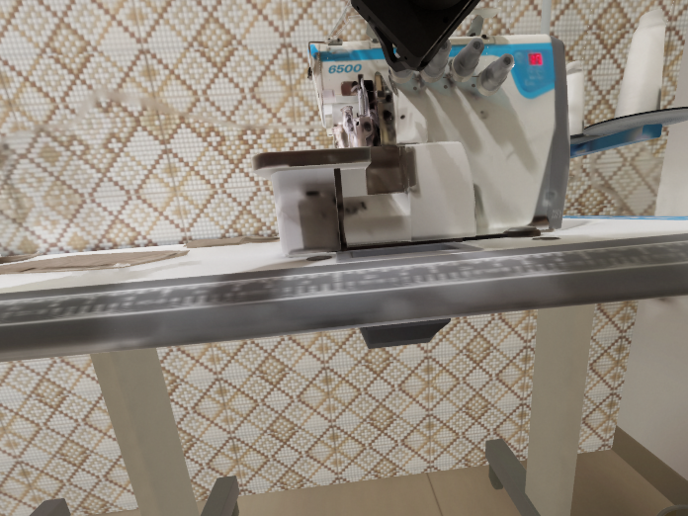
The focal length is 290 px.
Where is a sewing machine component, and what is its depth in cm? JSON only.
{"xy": [297, 200], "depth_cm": 30.6}
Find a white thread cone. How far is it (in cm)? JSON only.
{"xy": [650, 38], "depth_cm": 38.6}
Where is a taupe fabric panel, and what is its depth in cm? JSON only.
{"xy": [162, 257], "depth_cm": 38.4}
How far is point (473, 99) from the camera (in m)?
0.334
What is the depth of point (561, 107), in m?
0.346
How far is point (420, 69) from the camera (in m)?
0.233
